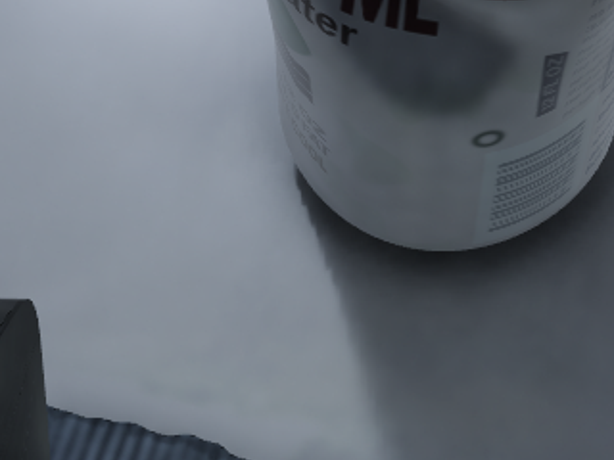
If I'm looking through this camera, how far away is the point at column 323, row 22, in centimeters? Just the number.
21.6
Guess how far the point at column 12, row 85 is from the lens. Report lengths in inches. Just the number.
11.9
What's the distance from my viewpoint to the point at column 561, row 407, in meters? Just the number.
0.269
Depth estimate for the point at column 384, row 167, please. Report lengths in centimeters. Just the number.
24.7
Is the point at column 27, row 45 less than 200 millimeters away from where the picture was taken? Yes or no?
No
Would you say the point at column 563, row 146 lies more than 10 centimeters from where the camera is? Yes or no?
Yes
